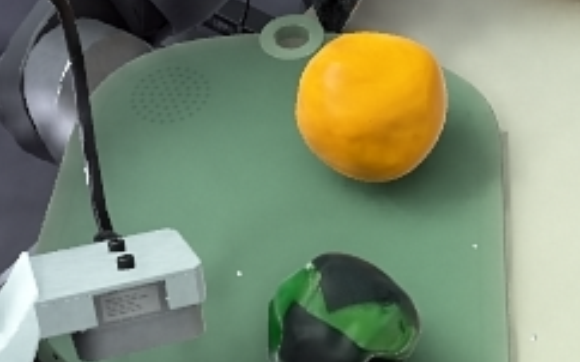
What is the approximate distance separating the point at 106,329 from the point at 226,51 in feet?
0.838

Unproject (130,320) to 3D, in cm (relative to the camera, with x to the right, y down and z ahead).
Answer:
(-5.0, 4.4, 36.1)

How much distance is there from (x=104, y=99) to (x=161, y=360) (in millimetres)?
159

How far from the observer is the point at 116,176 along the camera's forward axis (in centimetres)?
53.8

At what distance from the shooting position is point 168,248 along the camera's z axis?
1.251 feet

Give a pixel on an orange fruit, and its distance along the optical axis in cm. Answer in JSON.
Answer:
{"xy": [341, 135], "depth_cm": 48.5}

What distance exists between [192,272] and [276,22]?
10.31 inches

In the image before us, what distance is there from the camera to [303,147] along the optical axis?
1.763 ft

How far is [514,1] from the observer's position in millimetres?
607

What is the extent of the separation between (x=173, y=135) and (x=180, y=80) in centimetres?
3.8

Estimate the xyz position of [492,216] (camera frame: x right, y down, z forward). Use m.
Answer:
(0.089, 0.016, 0.506)

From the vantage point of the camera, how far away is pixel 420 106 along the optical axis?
488 millimetres

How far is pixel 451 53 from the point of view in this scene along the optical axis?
1.920 ft

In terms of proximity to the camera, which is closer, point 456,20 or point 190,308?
point 190,308

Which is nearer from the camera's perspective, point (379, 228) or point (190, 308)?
point (190, 308)

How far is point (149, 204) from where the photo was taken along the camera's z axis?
0.524m

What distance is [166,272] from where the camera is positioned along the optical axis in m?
0.358
